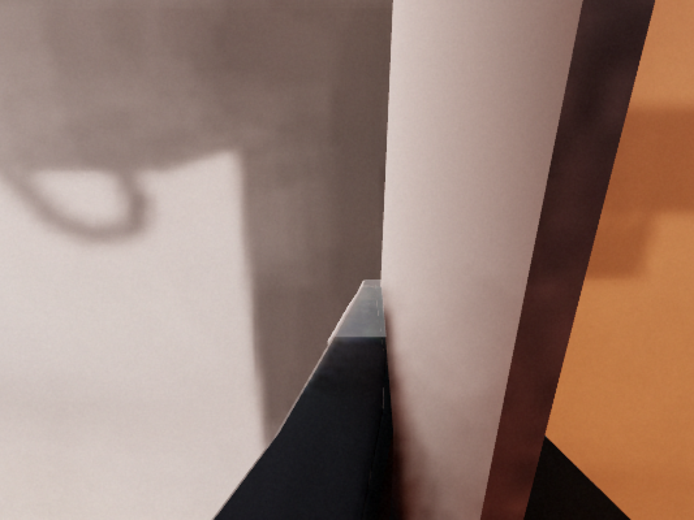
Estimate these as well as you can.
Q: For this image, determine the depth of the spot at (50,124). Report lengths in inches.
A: 5.2 inches
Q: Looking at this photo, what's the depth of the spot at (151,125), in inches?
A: 5.2 inches
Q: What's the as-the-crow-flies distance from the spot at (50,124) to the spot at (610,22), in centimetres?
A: 13.1 centimetres
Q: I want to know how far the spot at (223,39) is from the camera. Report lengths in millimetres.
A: 124 millimetres
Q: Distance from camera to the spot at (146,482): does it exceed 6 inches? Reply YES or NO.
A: YES
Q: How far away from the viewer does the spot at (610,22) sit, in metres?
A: 0.017 metres
